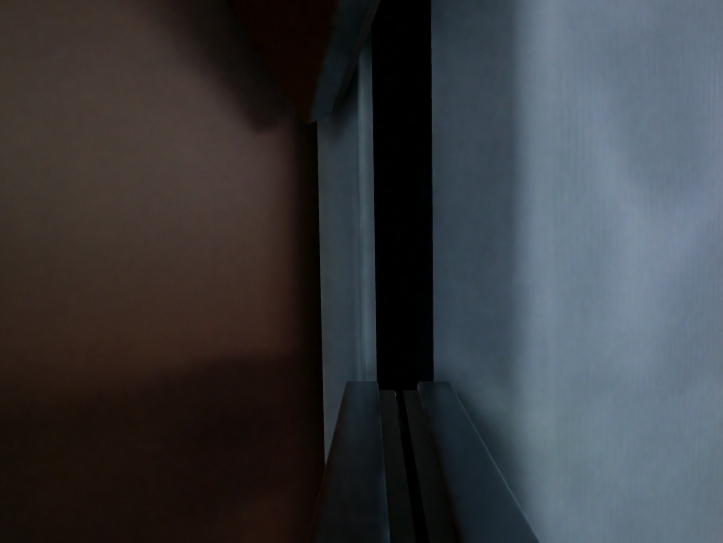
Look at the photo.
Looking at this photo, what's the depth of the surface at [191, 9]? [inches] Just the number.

4

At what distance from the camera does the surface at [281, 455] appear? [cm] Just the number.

13

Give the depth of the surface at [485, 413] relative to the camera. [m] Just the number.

0.09

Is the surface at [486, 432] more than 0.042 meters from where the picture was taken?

yes

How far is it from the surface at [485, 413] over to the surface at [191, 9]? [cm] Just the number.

7

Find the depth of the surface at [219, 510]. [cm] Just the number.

12

